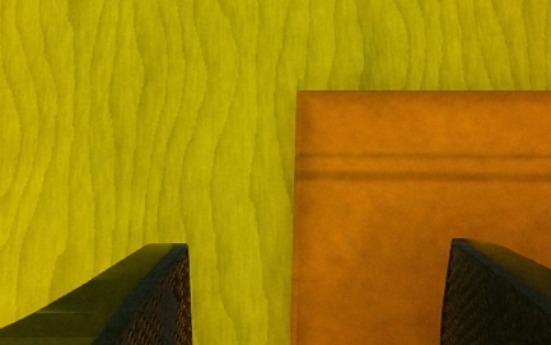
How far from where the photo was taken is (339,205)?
145 mm

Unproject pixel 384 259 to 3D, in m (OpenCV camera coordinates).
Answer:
(0.020, 0.016, 0.140)

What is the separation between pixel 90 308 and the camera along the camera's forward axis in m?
0.079

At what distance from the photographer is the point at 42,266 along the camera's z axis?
0.149m

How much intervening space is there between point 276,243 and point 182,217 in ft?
0.063

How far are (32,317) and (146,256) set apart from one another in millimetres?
25

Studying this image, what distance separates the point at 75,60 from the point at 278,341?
73 millimetres

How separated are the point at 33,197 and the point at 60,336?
0.089 m

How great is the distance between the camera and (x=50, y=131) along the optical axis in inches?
6.26

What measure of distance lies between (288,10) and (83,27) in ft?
0.144

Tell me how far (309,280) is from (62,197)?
52 millimetres

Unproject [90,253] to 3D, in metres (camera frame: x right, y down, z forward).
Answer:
(-0.035, 0.016, 0.149)

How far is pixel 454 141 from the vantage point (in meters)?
0.148

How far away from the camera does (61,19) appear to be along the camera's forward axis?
16.9 cm

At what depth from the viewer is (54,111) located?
0.161 metres

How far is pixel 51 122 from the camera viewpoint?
0.524 feet

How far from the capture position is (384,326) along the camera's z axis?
0.446 feet

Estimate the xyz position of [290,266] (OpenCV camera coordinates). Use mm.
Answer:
(3, 18, 146)
